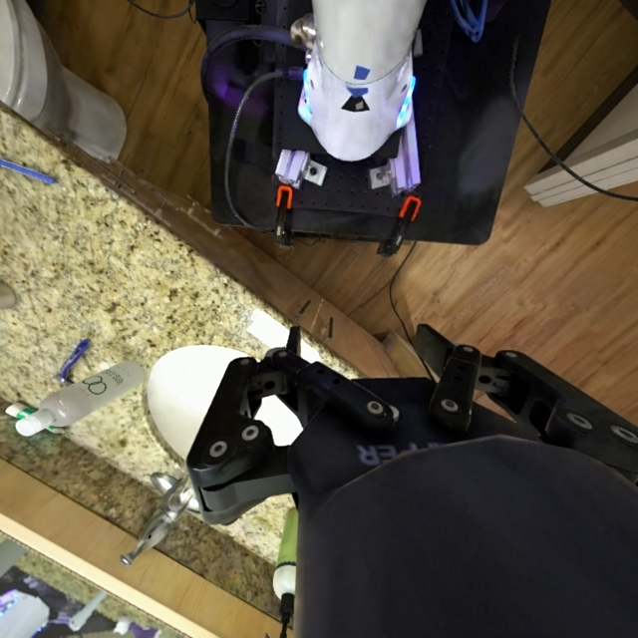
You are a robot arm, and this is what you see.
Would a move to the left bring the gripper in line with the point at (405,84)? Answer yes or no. No.
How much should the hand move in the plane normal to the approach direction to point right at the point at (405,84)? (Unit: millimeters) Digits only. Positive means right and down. 89, -255
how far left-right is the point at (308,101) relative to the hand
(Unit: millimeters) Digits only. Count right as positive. -37
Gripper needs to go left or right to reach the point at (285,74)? left
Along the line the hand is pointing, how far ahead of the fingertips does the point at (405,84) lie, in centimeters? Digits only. 21.0
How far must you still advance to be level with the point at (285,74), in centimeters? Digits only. 29.1
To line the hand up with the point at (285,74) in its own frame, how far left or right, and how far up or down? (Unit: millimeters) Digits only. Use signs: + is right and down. -72, -305
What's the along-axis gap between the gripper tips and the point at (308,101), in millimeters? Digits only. 260
